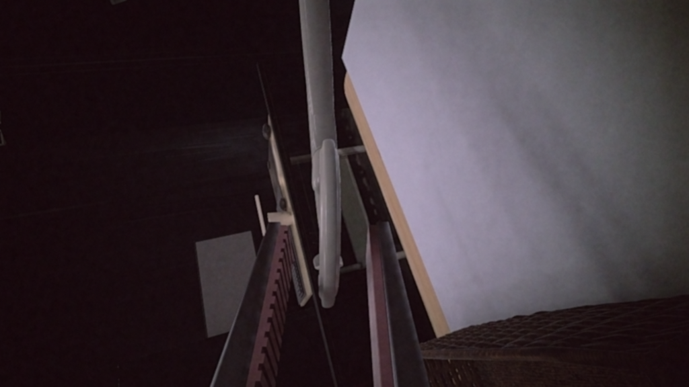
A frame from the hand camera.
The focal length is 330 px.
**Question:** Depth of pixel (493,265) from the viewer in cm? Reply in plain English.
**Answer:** It's 40.6 centimetres away.

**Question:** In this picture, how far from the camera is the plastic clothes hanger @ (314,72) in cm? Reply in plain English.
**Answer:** Depth: 15.1 centimetres.

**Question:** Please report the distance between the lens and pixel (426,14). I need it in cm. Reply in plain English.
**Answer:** 44.0 centimetres from the camera.

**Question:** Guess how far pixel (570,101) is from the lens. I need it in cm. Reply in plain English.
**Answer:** I'd estimate 28.0 centimetres.

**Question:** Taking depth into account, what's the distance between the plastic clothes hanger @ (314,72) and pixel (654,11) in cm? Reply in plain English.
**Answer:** About 23.9 centimetres.

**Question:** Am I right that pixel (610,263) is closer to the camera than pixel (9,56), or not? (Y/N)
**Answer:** Y

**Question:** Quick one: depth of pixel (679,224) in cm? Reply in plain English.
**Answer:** About 22.5 centimetres.

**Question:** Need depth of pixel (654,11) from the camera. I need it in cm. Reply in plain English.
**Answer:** 21.7 centimetres.

